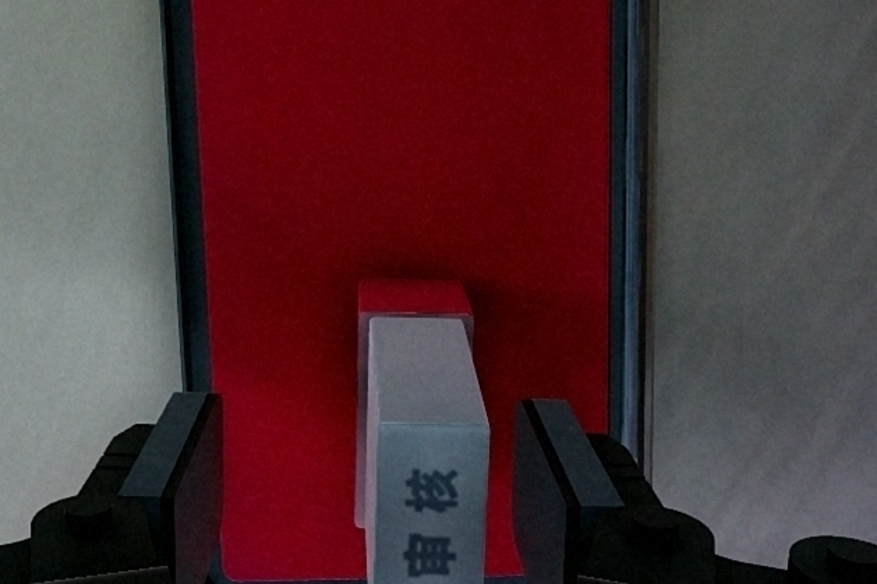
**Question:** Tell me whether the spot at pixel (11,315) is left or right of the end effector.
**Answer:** Left

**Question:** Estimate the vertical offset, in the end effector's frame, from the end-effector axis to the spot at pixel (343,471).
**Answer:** Down: 1.8 cm

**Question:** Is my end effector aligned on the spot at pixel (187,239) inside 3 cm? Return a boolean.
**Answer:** False

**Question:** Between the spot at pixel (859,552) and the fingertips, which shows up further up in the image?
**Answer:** The fingertips

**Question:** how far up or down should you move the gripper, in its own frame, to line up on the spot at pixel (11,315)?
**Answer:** Up: 0.9 cm

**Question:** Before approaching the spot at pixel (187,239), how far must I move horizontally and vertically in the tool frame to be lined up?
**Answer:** Left: 3.3 cm, up: 2.5 cm

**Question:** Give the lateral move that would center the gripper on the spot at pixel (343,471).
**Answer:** Left: 0.4 cm

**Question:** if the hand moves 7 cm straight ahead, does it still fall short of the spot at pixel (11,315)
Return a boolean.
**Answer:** False

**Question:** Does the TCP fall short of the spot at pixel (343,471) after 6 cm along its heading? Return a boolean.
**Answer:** False

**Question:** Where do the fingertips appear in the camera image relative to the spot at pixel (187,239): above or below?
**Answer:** Below

